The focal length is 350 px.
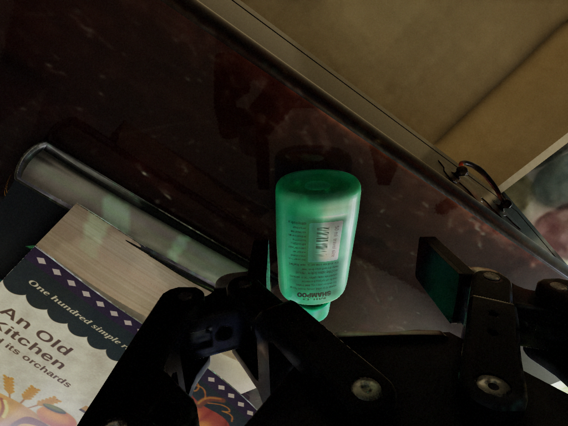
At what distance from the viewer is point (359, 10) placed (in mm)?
381

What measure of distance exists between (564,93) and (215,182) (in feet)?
1.265

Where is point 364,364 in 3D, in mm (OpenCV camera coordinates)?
(18, 33, 77)

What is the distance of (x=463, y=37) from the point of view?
40.3cm

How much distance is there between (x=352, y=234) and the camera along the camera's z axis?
17.4cm

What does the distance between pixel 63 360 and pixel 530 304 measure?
0.192m

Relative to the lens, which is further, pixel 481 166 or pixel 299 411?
pixel 481 166

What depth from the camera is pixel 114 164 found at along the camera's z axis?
0.543 feet

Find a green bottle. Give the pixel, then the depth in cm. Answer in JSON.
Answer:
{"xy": [318, 231], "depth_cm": 16.5}

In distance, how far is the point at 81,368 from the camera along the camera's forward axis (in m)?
0.164

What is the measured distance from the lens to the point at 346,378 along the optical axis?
0.073 metres

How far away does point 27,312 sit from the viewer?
0.148 m

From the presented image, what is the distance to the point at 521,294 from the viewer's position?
4.68 inches

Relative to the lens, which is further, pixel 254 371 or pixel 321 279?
pixel 321 279

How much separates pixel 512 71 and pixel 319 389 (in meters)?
0.494

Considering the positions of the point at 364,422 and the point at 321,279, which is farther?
the point at 321,279

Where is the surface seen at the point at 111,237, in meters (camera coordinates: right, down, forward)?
(-0.075, 0.010, 0.152)

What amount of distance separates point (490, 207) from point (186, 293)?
270mm
